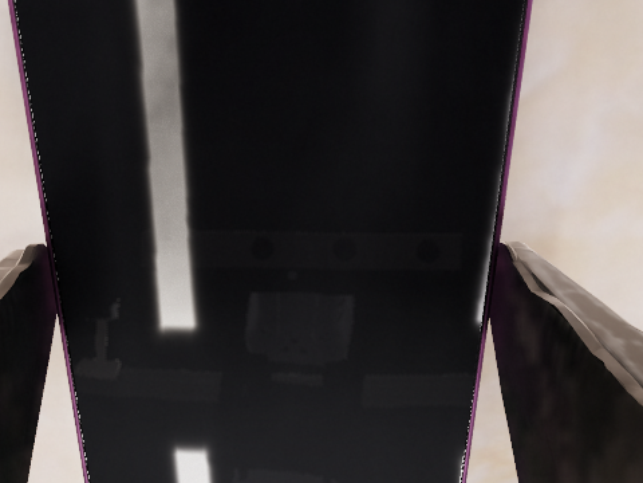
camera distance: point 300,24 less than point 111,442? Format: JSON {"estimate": true}
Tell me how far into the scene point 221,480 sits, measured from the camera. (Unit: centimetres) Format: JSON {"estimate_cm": 16.4}
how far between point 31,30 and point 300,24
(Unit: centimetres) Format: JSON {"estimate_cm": 3.7}
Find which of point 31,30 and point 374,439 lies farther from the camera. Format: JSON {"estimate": "point 374,439"}
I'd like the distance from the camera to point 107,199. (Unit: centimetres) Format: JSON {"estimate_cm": 13.4}
